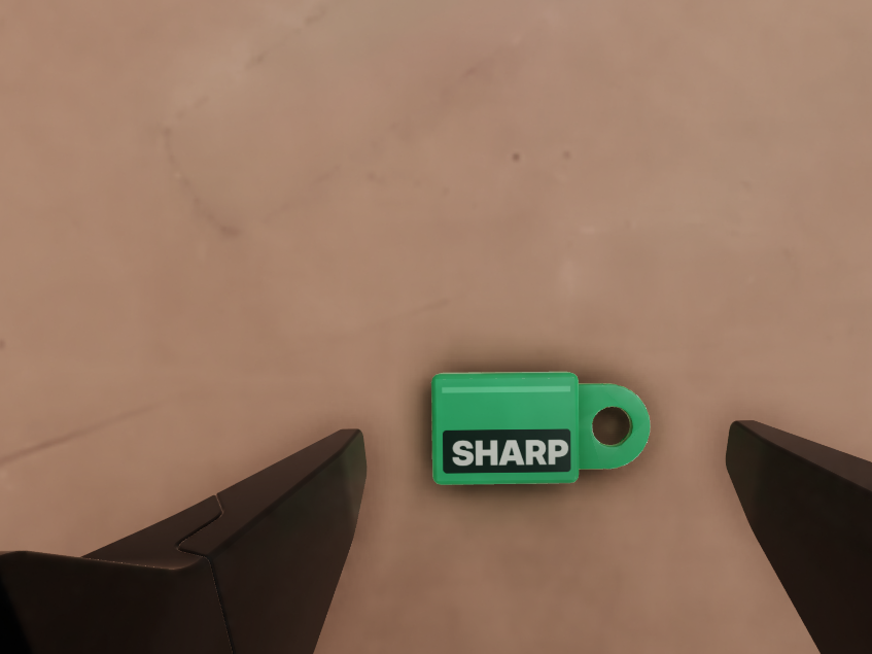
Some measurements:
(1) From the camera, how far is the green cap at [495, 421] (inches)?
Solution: 5.0in
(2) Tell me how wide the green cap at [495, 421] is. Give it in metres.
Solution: 0.026m
